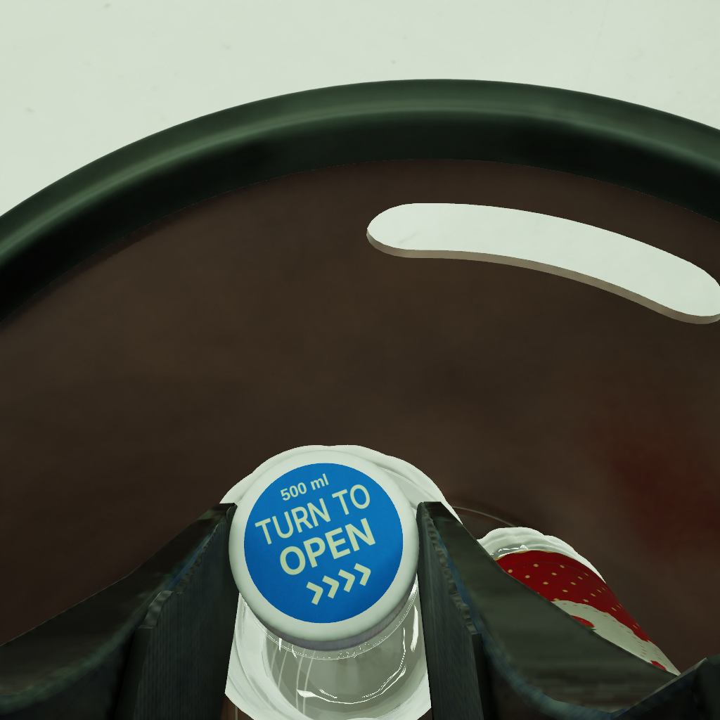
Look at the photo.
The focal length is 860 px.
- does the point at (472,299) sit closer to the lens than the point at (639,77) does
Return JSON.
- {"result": true}
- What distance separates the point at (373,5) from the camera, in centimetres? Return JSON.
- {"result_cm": 45.3}
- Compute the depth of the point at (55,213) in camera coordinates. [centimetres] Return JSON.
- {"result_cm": 12.8}
